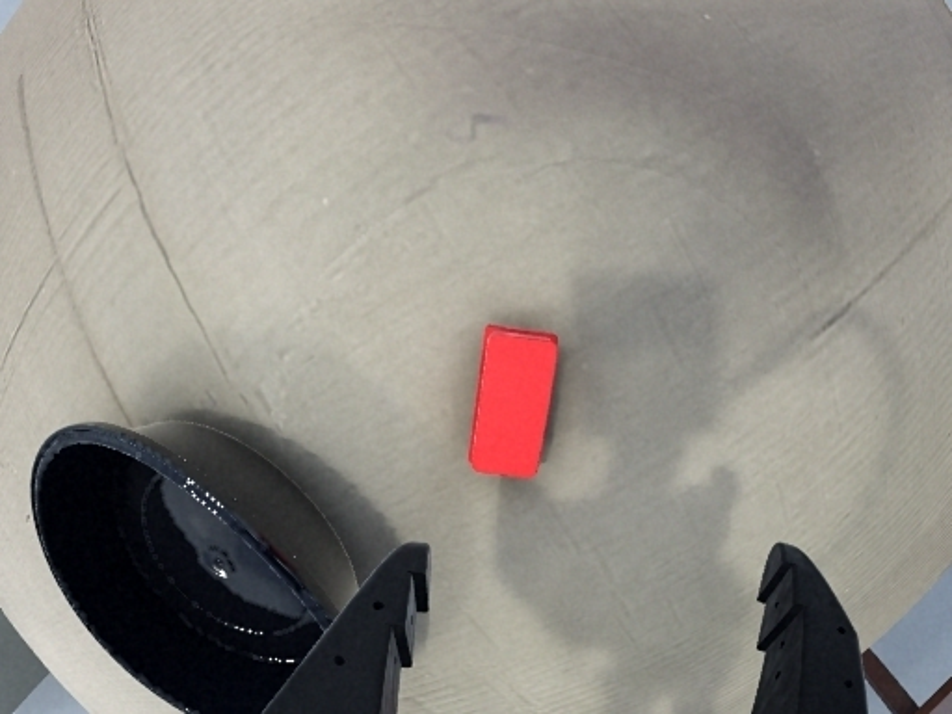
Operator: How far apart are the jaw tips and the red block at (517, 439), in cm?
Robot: 4 centimeters
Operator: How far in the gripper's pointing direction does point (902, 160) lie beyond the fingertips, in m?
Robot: 0.07 meters
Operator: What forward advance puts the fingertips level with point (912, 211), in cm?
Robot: 7 centimeters
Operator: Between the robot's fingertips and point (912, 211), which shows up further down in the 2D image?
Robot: The robot's fingertips
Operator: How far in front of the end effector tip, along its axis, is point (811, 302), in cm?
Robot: 6 centimeters
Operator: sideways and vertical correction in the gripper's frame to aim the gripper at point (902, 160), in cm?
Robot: 17 centimeters right, 9 centimeters up
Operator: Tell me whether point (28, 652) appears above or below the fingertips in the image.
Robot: Below
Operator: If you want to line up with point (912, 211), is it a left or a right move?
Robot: Right
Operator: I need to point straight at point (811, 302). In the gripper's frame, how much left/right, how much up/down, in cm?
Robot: 11 centimeters right, 3 centimeters up
